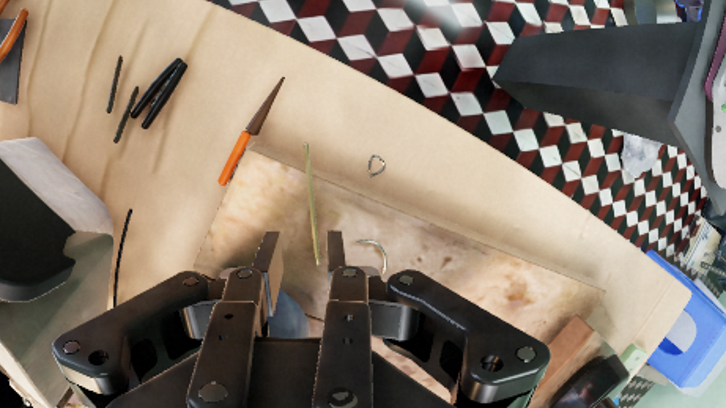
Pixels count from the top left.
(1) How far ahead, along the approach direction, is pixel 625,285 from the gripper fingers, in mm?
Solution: 91 millimeters.
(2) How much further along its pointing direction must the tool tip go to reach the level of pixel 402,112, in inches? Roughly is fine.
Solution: 3 inches.
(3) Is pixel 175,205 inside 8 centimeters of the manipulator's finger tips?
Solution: No.
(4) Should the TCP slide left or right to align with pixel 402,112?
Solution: Right.
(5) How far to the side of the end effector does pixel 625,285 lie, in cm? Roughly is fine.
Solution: Right by 34 centimeters.
